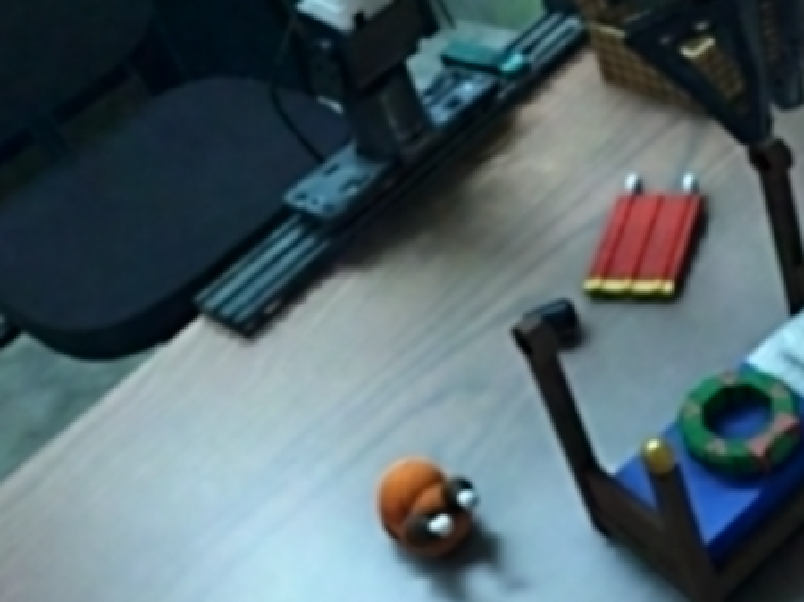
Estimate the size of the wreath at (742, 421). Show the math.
True size ≈ 6.7 cm
Edge pixels: (677, 421), (801, 421)
Apparent size = 801 - 677 = 124 px
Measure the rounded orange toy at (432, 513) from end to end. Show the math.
True size ≈ 5.7 cm
Edge pixels: (378, 488), (468, 529)
Apparent size = sqrt((468 - 378)^2 + (529 - 488)^2) = 99 px
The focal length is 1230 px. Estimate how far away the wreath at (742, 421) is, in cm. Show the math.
Distance = focal length * true size / apparent size = 1230 * 6.7 / 124 = 66.5 cm
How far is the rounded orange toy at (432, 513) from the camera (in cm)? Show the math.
Distance = focal length * true size / apparent size = 1230 * 5.7 / 99 = 70.8 cm
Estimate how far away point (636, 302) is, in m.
0.84
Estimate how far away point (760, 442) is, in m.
0.64
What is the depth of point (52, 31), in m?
1.73
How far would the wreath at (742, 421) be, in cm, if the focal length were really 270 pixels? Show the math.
Distance = focal length * true size / apparent size = 270 * 6.7 / 124 = 14.6 cm
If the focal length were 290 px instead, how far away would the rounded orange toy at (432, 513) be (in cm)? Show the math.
Distance = focal length * true size / apparent size = 290 * 5.7 / 99 = 16.7 cm
